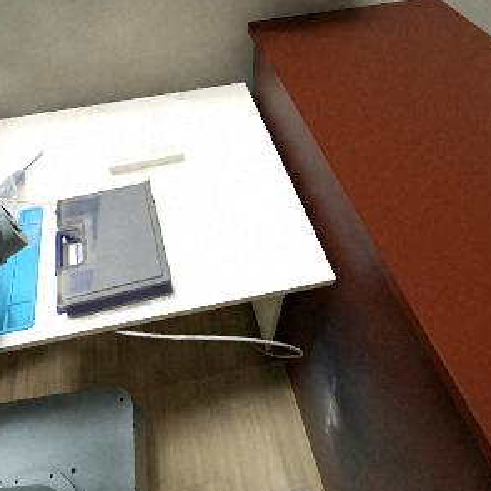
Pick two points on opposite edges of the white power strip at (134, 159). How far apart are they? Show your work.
True size ≈ 17.7 cm
Opposite edges: (108, 165), (183, 150)
Size in pixels = √((183 − 108)² + (165 − 150)²) = 76 px
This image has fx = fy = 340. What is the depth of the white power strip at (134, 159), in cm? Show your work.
Depth = focal length × true size ÷ size in pixels = 340 × 17.7 ÷ 76 = 79.2 cm
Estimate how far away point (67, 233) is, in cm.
66.6
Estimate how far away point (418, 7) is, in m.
0.90
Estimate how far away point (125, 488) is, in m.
0.84
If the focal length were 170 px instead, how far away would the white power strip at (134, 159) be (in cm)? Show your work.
Depth = focal length × true size ÷ size in pixels = 170 × 17.7 ÷ 76 = 39.6 cm
